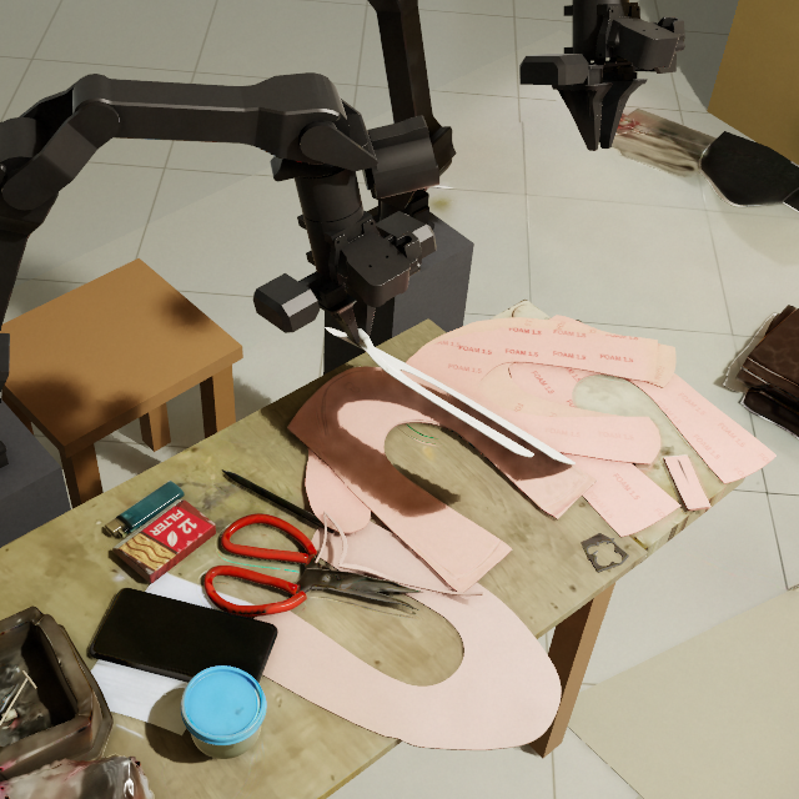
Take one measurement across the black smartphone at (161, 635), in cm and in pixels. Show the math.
Actual span: about 16.2 cm
Edges: (103, 621), (266, 662)
Span in pixels = sqrt((266 - 103)^2 + (662 - 621)^2) = 168 px
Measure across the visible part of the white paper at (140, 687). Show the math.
Actual span: about 4.5 cm
Edges: (133, 717), (145, 671)
Span in pixels = sqrt((145 - 133)^2 + (717 - 671)^2) = 48 px
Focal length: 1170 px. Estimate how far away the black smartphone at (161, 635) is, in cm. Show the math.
Distance from the camera = focal length * actual span / span in pixels = 1170 * 16.2 / 168 = 112.8 cm
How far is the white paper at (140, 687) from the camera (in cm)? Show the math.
Distance from the camera = focal length * actual span / span in pixels = 1170 * 4.5 / 48 = 109.7 cm
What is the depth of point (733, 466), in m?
1.300
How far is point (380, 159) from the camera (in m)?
1.054
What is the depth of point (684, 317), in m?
2.391
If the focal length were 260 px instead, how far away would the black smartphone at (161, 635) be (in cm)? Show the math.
Distance from the camera = focal length * actual span / span in pixels = 260 * 16.2 / 168 = 25.1 cm
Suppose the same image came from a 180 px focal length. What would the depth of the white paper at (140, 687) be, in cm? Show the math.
Distance from the camera = focal length * actual span / span in pixels = 180 * 4.5 / 48 = 16.9 cm
